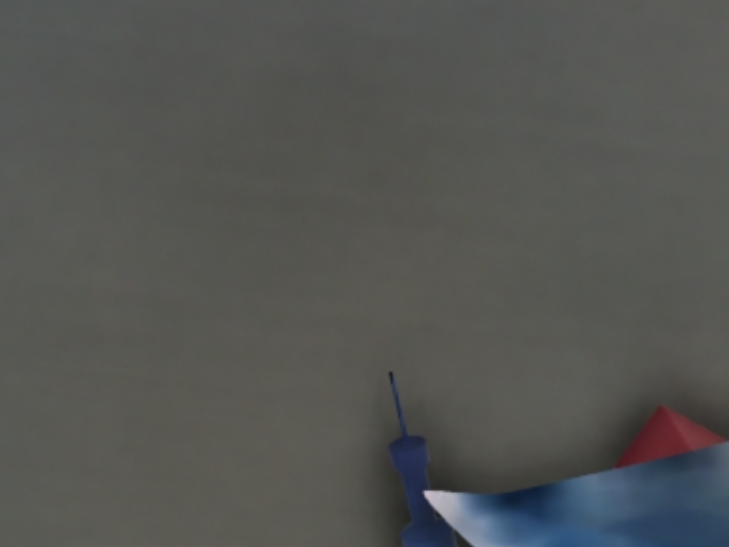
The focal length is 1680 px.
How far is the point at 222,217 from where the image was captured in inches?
9.78

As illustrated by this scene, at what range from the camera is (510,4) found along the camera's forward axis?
9.52 inches

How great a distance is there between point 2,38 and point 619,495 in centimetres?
11.0

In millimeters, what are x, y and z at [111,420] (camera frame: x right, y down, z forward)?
(-39, 23, 258)

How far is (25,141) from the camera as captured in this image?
0.241 metres

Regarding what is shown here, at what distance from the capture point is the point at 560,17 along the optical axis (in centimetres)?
24.3

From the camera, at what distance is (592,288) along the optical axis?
10.19 inches

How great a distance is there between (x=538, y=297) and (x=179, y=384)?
0.185 feet

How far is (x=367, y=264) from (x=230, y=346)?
0.024m

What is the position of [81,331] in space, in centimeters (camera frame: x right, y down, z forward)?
(-4.3, 0.9, 25.2)

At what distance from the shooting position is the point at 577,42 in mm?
245

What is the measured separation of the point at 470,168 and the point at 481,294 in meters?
0.020

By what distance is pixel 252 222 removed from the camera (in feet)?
0.818

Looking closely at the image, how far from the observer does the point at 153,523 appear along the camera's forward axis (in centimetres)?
26.5

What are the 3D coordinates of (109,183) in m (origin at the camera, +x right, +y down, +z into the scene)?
(-0.037, -0.013, 0.245)

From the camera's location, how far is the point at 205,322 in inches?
10.00

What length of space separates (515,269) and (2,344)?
7.8cm
